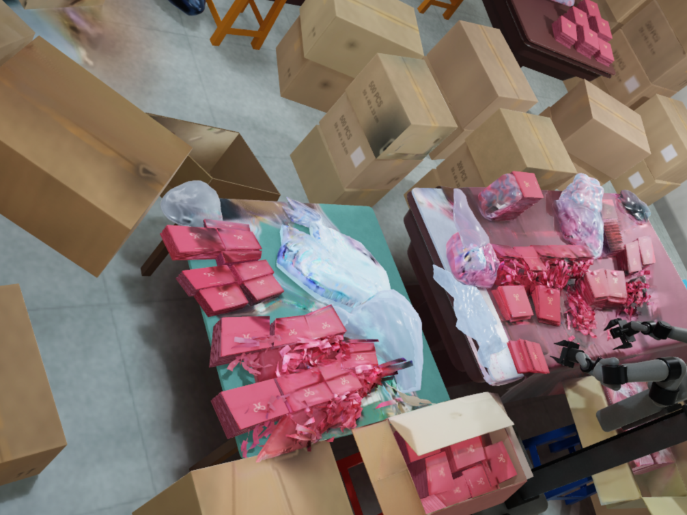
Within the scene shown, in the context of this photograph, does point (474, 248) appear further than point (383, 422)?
Yes

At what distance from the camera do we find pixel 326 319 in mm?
2927

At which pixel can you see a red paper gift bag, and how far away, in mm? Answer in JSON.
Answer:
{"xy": [532, 346], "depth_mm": 3278}

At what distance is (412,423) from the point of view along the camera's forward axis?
282.6 cm

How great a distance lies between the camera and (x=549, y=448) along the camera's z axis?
419.8 centimetres

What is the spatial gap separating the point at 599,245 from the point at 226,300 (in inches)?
83.70

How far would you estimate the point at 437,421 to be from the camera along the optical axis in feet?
9.478

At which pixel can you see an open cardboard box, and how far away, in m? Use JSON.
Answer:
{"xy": [431, 428], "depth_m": 2.843}

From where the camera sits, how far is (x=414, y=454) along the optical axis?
2835 mm

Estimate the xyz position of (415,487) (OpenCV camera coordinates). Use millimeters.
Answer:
(258, 822, 2709)

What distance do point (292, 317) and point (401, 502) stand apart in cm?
77.3

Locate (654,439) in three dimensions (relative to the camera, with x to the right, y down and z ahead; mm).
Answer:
(1224, 716, 2981)

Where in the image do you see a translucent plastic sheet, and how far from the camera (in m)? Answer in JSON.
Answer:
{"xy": [468, 300], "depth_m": 3.223}

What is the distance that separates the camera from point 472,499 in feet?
9.285

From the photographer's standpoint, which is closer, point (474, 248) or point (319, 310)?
point (319, 310)

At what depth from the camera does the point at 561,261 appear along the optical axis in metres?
3.649

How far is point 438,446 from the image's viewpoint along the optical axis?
278.6 cm

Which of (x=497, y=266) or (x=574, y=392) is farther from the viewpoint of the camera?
(x=574, y=392)

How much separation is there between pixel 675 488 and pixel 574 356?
1.099 meters

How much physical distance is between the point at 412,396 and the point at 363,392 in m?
0.212
